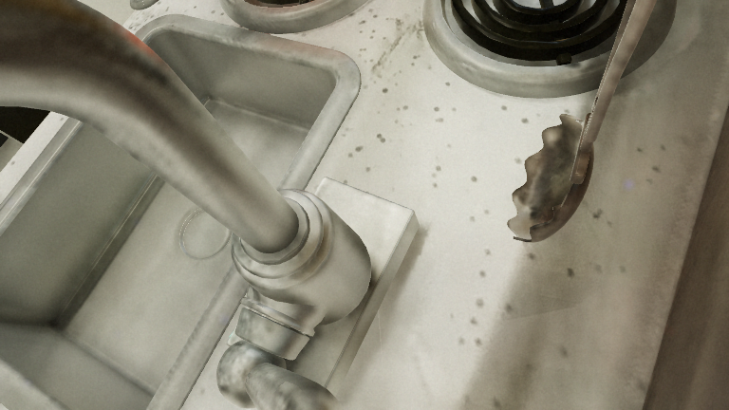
- which one closer to camera, the tap spout at [71, 60] or the tap lever at [267, 388]?
= tap spout
- How far from the camera would you say the hanging utensil at [551, 170] is? Answer in cm.
= 14.5
- Please report the distance between the lens and pixel [349, 218]. Answer in cm.
= 20.9
